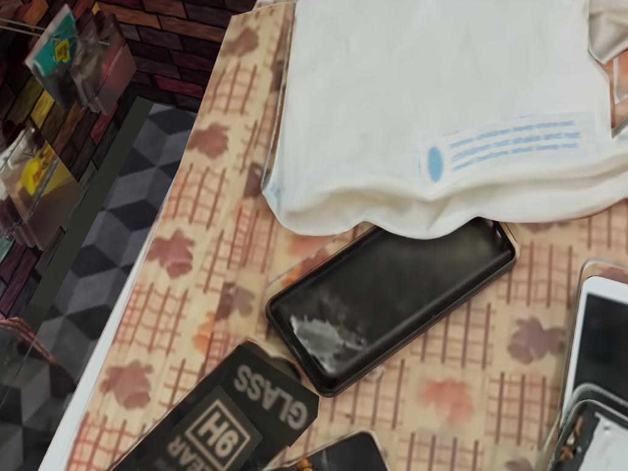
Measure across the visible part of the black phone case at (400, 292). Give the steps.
Real span ≈ 8.8 cm
Edges: (360, 235), (427, 330)
Apparent span = √((427 - 360)² + (330 - 235)²) = 116 px
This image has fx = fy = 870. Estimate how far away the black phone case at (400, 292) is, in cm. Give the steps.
Depth = focal length × real span / apparent span = 870 × 8.8 / 116 = 66.0 cm
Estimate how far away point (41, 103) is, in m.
1.336
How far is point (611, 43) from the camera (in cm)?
68.5
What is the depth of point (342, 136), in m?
0.661
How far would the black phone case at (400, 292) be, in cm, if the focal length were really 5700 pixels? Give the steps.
Depth = focal length × real span / apparent span = 5700 × 8.8 / 116 = 432.4 cm
